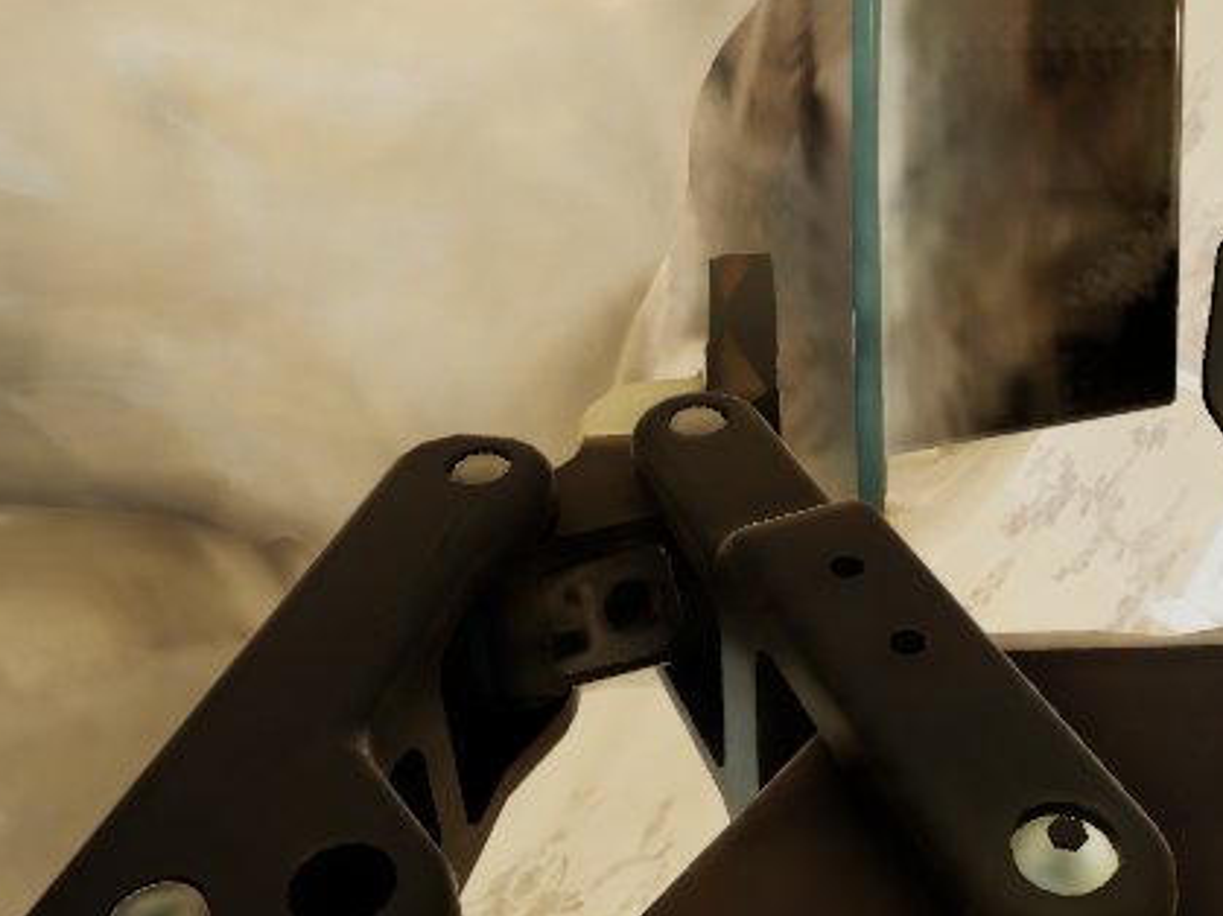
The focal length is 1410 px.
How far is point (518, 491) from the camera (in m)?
0.113
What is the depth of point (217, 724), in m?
0.090
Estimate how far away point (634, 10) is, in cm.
15.6
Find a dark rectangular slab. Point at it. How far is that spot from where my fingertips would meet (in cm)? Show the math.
Where the fingertips would meet: pixel (983, 306), depth ≈ 17.0 cm
Dark rectangular slab: pixel (1078, 147), depth ≈ 16.7 cm
Forward = object depth - fingertip depth = 16.7 - 17.0 = -0.3 cm
Right of the fingertips ≈ 1.1 cm
Down from the fingertips ≈ -1.9 cm
Distance = sqrt(forward^2 + right^2 + down^2) = sqrt((-0.3)^2 + 1.1^2 + (-1.9)^2) = 2.2 cm
